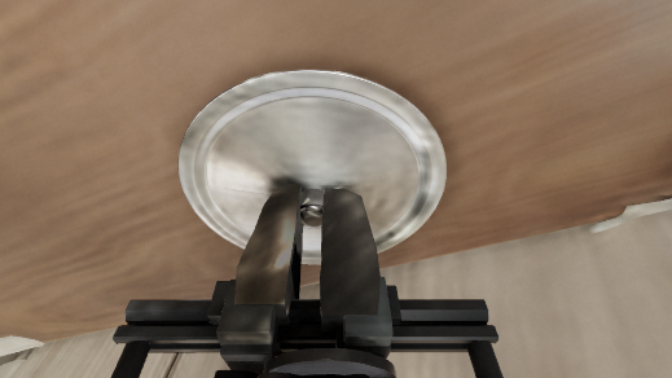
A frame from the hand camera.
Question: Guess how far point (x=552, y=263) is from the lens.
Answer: The depth is 13.9 centimetres.

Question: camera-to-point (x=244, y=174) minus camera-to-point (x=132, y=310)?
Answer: My estimate is 2.7 centimetres.

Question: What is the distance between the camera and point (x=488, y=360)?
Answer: Close to 7.8 centimetres.

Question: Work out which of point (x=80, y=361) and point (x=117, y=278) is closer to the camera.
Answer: Point (x=117, y=278) is in front.

